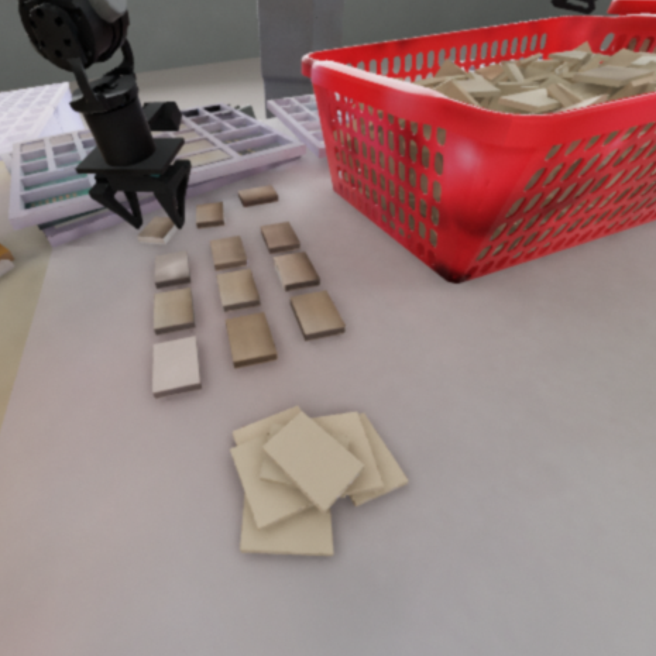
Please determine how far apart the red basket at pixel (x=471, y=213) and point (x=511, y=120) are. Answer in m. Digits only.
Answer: 0.085
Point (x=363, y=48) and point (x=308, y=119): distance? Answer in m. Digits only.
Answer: 0.285
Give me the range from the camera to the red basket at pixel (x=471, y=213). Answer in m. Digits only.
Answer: 0.330
